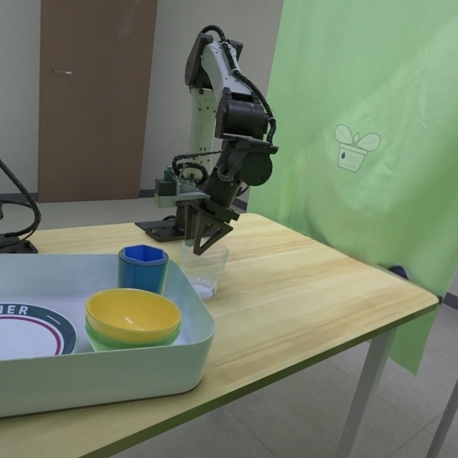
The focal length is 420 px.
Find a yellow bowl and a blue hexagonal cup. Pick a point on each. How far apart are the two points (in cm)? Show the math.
Yellow bowl: pixel (155, 313), depth ≈ 57.7 cm
Blue hexagonal cup: pixel (151, 256), depth ≈ 65.5 cm
Gap across the image ≈ 7.6 cm
Depth gap = 65.5 - 57.7 = 7.8 cm
Total distance = sqrt(gap across the image^2 + depth gap^2) = sqrt(7.6^2 + 7.8^2) = 10.9 cm
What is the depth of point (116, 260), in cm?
68.3
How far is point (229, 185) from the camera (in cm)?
73.5
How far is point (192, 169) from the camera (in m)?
0.952
